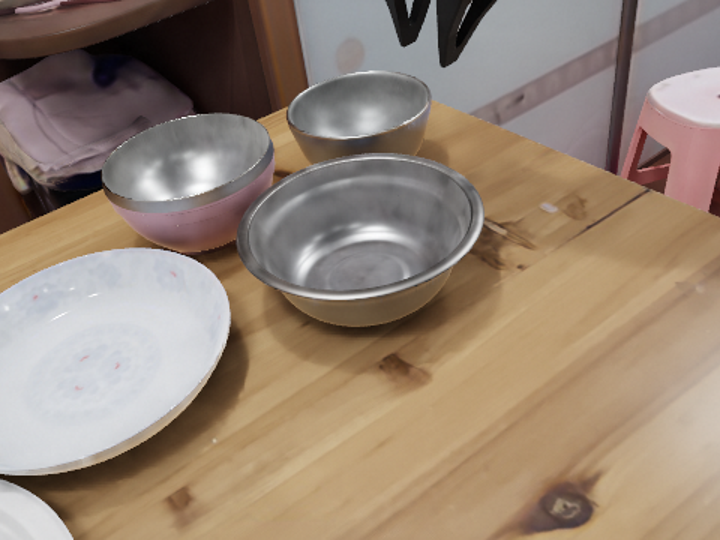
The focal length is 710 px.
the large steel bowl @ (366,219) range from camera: 51.4 centimetres
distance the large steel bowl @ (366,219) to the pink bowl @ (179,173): 16.2 centimetres
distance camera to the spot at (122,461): 38.3 centimetres
